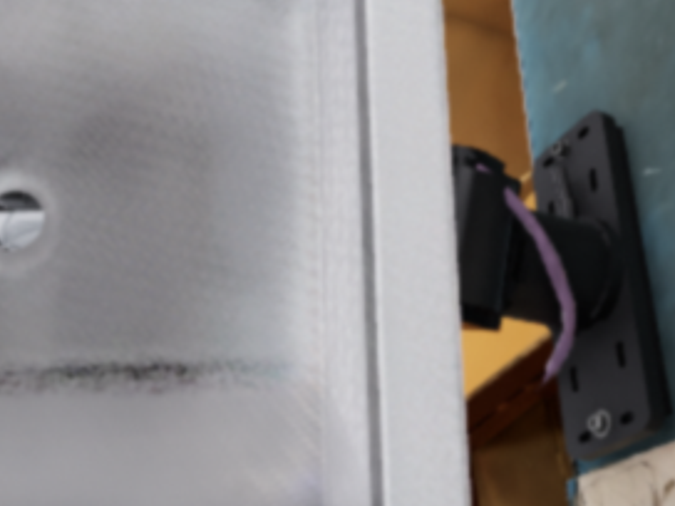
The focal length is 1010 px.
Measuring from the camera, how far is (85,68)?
0.182m

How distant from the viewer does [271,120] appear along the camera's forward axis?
0.179 m

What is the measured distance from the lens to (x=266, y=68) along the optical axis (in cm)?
18.2

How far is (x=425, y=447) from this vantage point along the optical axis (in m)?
0.142

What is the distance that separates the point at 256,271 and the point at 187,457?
3.3 centimetres

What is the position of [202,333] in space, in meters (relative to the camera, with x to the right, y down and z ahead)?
(-0.022, 0.014, 0.168)

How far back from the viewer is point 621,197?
0.569 m

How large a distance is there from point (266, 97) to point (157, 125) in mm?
20

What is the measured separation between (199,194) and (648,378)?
0.395 meters

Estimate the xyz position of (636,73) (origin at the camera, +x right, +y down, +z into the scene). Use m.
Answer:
(0.179, -0.107, 0.602)

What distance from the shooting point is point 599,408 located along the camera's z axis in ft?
1.779

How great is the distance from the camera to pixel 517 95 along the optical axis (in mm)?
1395

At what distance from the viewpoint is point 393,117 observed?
0.513 ft

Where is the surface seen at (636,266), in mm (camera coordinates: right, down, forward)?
(164, 8, 549)

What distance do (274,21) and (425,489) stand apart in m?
0.091

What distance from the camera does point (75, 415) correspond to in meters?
0.164
